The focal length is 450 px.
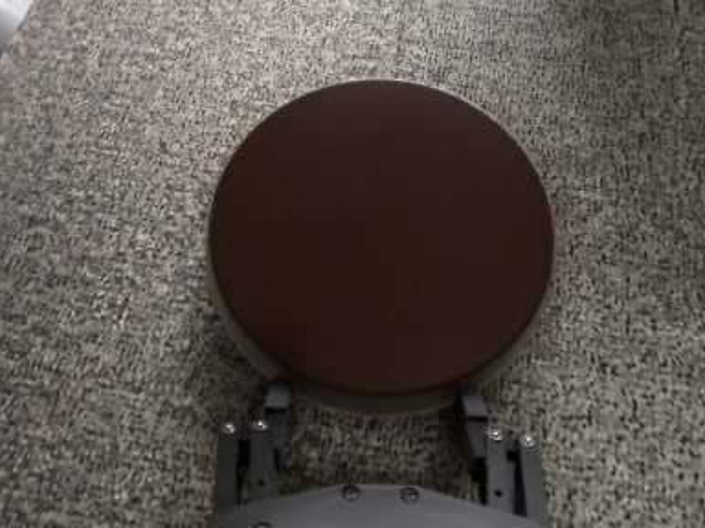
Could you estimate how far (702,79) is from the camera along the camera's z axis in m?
0.235

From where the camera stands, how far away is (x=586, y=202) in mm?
212

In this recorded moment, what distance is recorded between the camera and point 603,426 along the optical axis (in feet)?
0.593

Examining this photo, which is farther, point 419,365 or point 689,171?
point 689,171

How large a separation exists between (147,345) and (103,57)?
159mm

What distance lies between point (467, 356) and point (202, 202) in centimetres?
13.7

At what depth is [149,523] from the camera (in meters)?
0.170

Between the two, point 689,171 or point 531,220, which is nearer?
point 531,220

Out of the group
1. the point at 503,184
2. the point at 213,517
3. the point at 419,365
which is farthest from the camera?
the point at 503,184

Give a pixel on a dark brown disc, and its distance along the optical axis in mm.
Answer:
(393, 314), 173 mm

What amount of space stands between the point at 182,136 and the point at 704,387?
0.258 meters

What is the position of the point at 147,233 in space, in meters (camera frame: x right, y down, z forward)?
(-0.094, -0.014, 0.208)

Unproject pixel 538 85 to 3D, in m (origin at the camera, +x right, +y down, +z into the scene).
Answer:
(0.096, -0.092, 0.234)

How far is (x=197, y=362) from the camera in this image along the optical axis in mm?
189

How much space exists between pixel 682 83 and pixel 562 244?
117 millimetres

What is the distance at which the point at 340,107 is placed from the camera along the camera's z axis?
8.02 inches

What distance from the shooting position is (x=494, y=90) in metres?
0.233

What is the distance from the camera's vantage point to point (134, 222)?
20.9 cm
